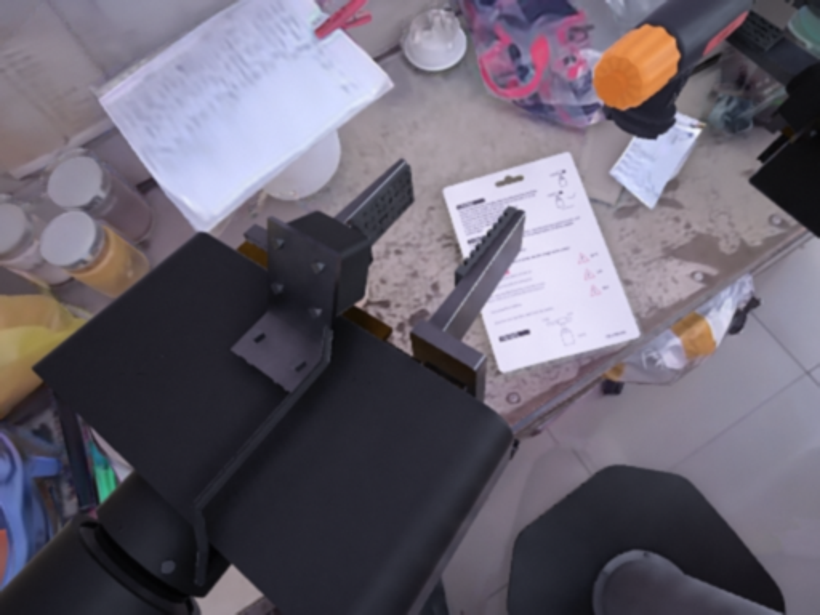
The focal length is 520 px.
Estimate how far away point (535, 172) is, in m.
0.541
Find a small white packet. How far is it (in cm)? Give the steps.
Position in the image: (649, 165)
Edge pixels: (631, 190), (683, 115)
Size in pixels = sqrt((683 - 631)^2 + (190 - 115)^2) = 91 px
True size: about 9.9 cm
Distance from the camera = focal length * true size / size in pixels = 520 * 9.9 / 91 = 56.6 cm
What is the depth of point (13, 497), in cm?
42.7
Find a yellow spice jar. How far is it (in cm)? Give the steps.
Position in the image: (96, 273)
Edge pixels: (91, 287), (128, 243)
Size in pixels = sqrt((128 - 91)^2 + (287 - 243)^2) = 57 px
True size: about 5.5 cm
Distance from the camera = focal length * true size / size in pixels = 520 * 5.5 / 57 = 50.2 cm
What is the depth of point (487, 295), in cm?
20.4
